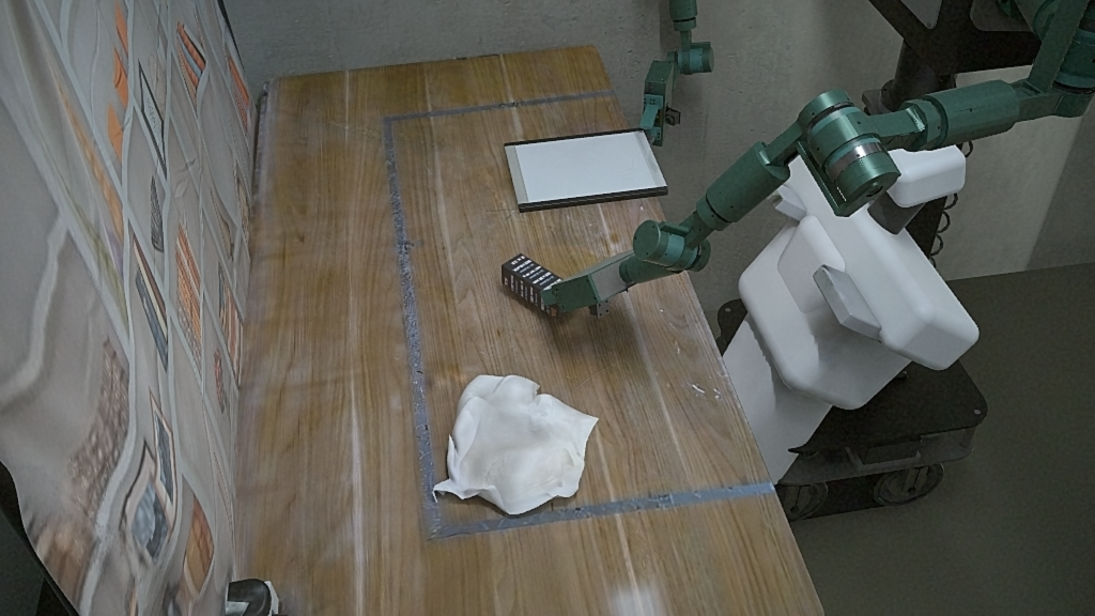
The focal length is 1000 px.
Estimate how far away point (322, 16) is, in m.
2.144
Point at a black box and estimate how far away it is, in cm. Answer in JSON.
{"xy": [537, 277], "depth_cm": 160.7}
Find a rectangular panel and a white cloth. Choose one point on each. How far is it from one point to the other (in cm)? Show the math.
Rectangular panel: at (579, 179), depth ≈ 188.2 cm
White cloth: at (502, 421), depth ≈ 145.8 cm
Offset across the image ≈ 42.6 cm
Depth offset = 188.2 − 145.8 = 42.4 cm
Straight-line distance = √(offset across the image² + depth offset²) = √(42.6² + 42.4²) = 60.1 cm
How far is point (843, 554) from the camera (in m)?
2.284
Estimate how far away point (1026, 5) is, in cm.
131.0
